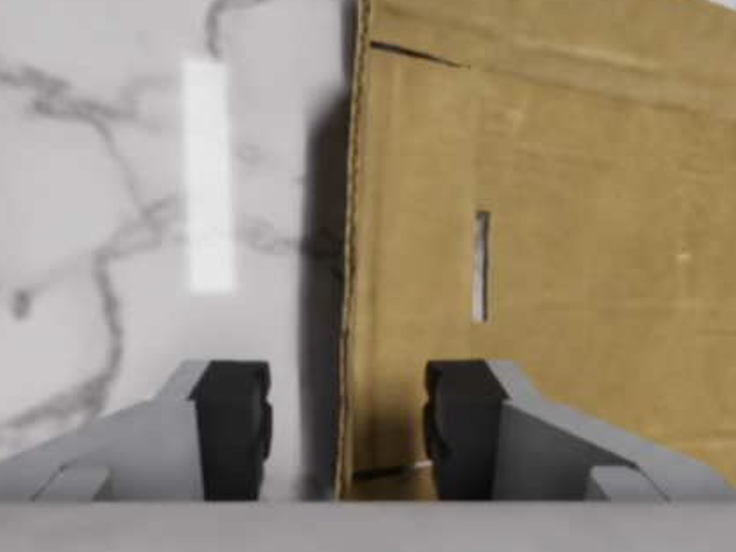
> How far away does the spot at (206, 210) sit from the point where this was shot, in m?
About 0.107 m.
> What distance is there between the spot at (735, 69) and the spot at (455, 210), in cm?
About 10.5 cm.
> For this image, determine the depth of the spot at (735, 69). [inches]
About 6.1 in.
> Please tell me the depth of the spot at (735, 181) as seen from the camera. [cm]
About 16.5 cm.
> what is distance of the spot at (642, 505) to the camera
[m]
About 0.038 m.
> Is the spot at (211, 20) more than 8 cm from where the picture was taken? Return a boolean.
True
